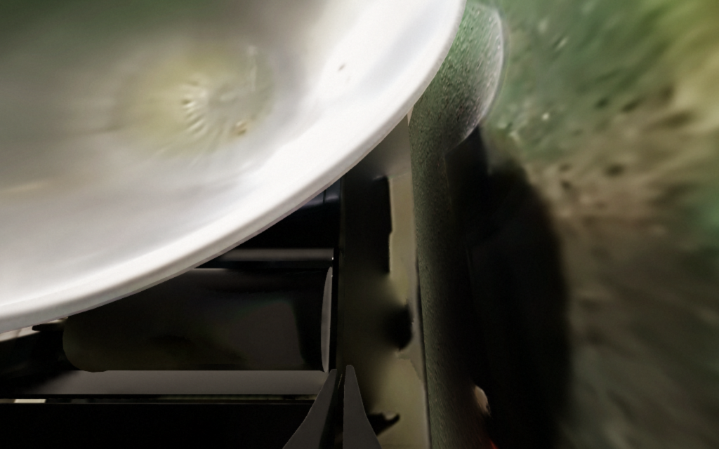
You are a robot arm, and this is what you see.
How far does the hand have to reach forward to get level with the spot at x=137, y=99?
Along where the gripper points, the separation between its tips and the spot at x=137, y=99 is 109 millimeters.

How far are the gripper fingertips from the spot at x=253, y=306?
The gap from the gripper tips to the spot at x=253, y=306 is around 63 millimeters.

Do I correct left or right to get aligned with the spot at x=76, y=222?
The lateral correction needed for the spot at x=76, y=222 is to the left.

Relative to the gripper's current aim, how far over and up or down is the spot at x=137, y=99?
The sideways and vertical offset from the gripper's axis to the spot at x=137, y=99 is 171 millimeters to the left and 157 millimeters up.

What's the remaining forward stroke to the spot at x=76, y=222?
Depth-wise, along the approach, the spot at x=76, y=222 lies in front of the fingers by 15 millimeters.

